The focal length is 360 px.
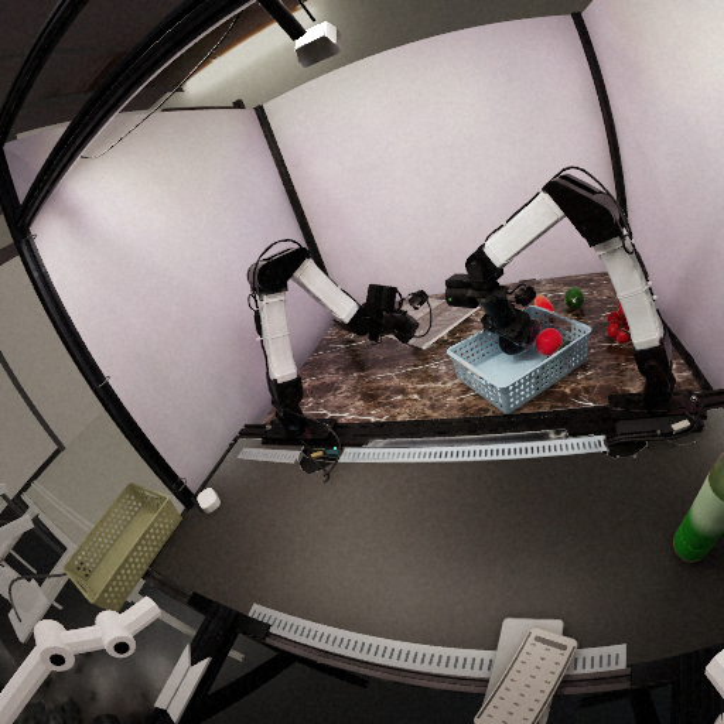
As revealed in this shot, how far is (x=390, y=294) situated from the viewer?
862 mm

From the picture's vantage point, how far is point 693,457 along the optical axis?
0.407 metres

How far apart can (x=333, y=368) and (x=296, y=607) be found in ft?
2.411

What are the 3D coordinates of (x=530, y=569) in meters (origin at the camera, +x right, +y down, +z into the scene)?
(0.238, 0.292, 0.404)

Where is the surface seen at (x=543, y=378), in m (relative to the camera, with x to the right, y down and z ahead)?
(0.380, 0.034, 0.678)

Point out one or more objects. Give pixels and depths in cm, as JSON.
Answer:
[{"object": "red round fruit", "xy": [553, 341], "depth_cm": 75.3}, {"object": "olive basket", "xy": [123, 549], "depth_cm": 65.0}, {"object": "blue plastic basket", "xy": [502, 389], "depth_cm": 64.6}]

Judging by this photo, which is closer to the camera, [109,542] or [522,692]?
[522,692]

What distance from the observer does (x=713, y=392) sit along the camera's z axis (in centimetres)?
48.1

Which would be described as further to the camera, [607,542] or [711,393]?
[711,393]

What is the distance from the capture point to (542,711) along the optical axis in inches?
8.64

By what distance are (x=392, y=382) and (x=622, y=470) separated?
1.963 feet

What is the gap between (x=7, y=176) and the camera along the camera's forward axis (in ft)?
1.169

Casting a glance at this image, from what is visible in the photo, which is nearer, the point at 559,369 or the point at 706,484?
the point at 706,484

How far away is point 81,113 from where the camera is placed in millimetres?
249

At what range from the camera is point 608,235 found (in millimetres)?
409

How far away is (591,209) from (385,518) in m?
0.594

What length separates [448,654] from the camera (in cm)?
34.0

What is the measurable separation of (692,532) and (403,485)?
1.602ft
